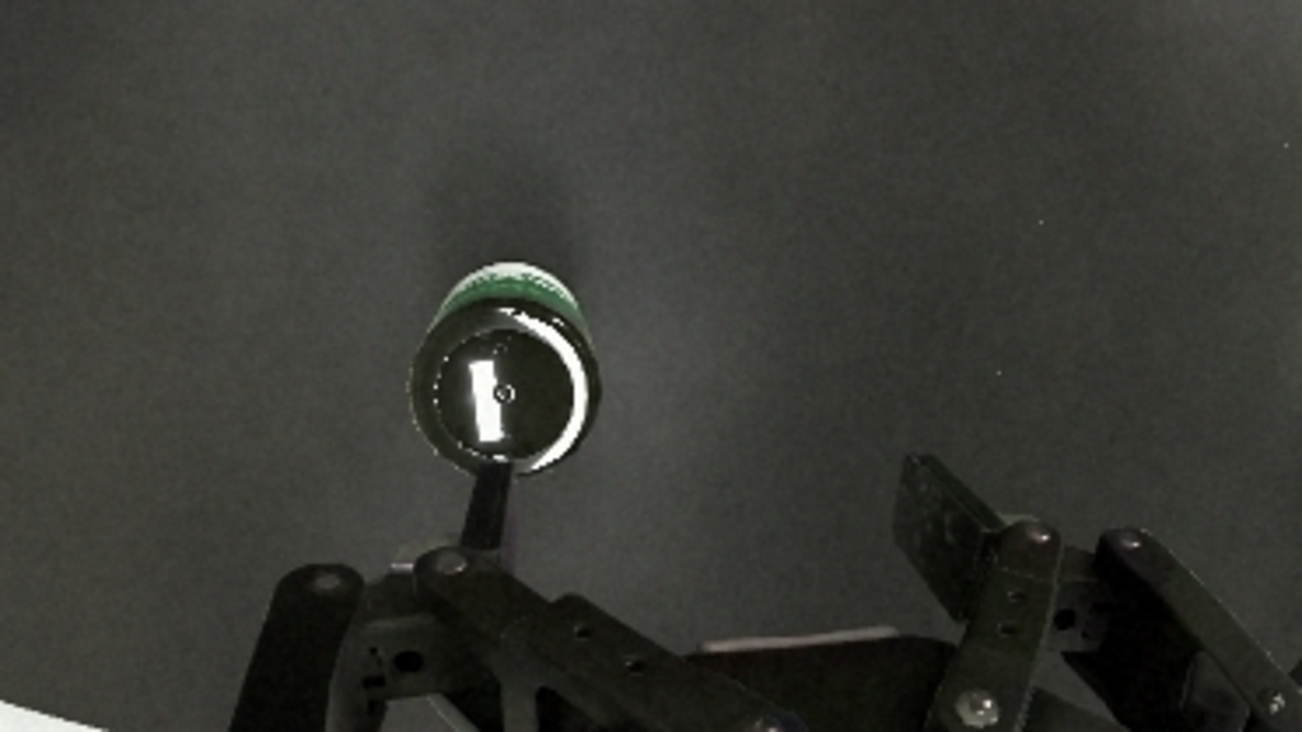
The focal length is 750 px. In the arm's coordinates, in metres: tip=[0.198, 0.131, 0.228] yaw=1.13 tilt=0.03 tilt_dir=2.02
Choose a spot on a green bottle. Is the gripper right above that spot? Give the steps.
Green bottle: at (502, 316)
Spot straight below the gripper: (618, 301)
Offset right in the image ~ -0.049 m
Offset up in the image ~ 0.020 m
Image right, in the arm's axes = (cos(yaw), sin(yaw)) = (cos(1.13), sin(1.13)) = (0.427, 0.904)
Image up, in the arm's axes = (-sin(yaw), cos(yaw)) = (-0.904, 0.427)
Move = offset right * image right + offset up * image up = -0.049 * (0.427, 0.904) + 0.020 * (-0.904, 0.427) = (-0.039, -0.036) m
New position = tip + move = (0.198, 0.131) + (-0.039, -0.036) = (0.159, 0.095) m
Length of the move = sqrt((-0.039)**2 + (-0.036)**2) = 0.053 m
Lined up (within 0.02 m)? 0.053 >= 0.02, so no
